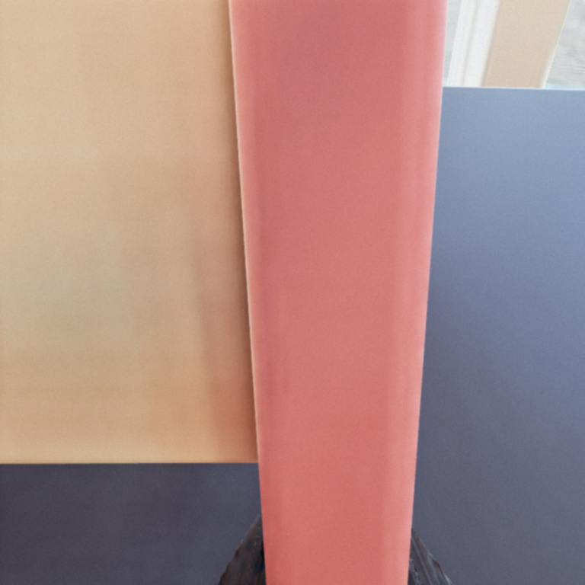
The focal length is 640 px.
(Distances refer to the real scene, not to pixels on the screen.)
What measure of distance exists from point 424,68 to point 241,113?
11 mm

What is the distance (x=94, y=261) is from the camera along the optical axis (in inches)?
1.95

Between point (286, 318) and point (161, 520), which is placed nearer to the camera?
point (286, 318)

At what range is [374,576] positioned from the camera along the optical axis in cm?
5.4

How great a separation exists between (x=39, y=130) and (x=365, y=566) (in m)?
0.043

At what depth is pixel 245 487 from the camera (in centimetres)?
16.0

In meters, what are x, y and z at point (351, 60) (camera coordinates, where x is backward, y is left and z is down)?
(-0.036, -0.003, -0.013)

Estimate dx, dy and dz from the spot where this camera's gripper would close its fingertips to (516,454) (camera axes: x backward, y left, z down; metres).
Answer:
(-0.069, -0.052, 0.005)

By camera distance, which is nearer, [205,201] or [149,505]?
[205,201]

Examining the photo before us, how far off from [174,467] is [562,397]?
10.5 cm

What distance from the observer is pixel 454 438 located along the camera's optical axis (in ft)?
0.547

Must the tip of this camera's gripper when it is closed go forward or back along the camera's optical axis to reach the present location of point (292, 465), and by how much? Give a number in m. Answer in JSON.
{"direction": "back", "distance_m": 0.046}

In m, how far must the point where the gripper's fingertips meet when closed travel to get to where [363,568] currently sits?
0.043

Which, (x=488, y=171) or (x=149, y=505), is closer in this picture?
(x=149, y=505)

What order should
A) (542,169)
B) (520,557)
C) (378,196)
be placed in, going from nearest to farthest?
(378,196) → (520,557) → (542,169)

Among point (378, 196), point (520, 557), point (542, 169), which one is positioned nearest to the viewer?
point (378, 196)

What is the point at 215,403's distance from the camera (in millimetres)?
55

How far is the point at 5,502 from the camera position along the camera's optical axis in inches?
6.31

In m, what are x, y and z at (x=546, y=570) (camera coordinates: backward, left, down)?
(-0.146, -0.058, 0.064)

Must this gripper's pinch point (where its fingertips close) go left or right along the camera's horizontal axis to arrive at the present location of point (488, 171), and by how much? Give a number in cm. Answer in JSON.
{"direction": "right", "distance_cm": 6.6}

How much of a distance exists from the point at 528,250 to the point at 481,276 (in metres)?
0.020

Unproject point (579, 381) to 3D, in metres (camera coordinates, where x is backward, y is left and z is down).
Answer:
(-0.176, -0.079, 0.025)

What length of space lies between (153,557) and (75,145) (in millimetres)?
129

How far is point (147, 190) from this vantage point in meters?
0.047

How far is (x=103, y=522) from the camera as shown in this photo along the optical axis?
0.512ft

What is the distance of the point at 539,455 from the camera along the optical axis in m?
0.163

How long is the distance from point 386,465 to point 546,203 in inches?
7.62
